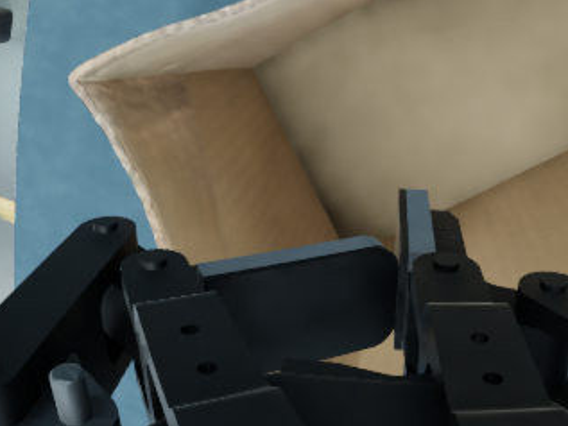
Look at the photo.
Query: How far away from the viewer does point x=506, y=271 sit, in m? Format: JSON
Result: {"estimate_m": 0.264}
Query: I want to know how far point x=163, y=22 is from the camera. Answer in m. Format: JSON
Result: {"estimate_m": 0.357}
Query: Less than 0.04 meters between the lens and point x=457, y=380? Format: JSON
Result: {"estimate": false}
